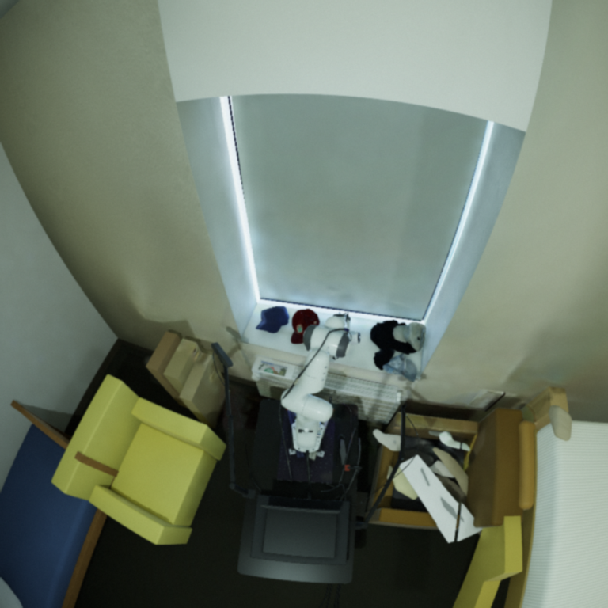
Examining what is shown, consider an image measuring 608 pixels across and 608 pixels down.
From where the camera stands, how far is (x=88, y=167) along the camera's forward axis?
4.233 ft

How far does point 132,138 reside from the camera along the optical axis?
111.5 centimetres

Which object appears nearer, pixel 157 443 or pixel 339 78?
pixel 339 78

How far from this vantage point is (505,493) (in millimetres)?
1216

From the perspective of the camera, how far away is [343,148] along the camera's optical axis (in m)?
1.35

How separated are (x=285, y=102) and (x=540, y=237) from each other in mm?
1231

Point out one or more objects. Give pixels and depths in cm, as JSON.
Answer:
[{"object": "carton", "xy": [180, 370], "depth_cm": 207.9}, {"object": "navy cap", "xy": [271, 322], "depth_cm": 214.9}]

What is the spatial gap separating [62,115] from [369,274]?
6.560ft

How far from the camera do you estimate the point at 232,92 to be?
89.2 centimetres

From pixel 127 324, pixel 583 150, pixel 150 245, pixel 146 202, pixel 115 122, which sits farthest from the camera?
pixel 127 324

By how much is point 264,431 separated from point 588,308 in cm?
188.9

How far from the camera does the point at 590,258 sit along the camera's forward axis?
91.0 centimetres

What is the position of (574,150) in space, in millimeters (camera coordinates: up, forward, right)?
(500, 669, 883)

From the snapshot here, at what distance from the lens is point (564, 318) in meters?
1.18

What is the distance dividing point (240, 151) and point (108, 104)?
725 mm

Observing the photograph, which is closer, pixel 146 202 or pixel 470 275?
pixel 470 275

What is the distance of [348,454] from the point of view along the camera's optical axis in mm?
1640

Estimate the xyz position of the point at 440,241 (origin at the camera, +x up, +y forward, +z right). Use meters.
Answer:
(0.342, 1.599, 0.753)
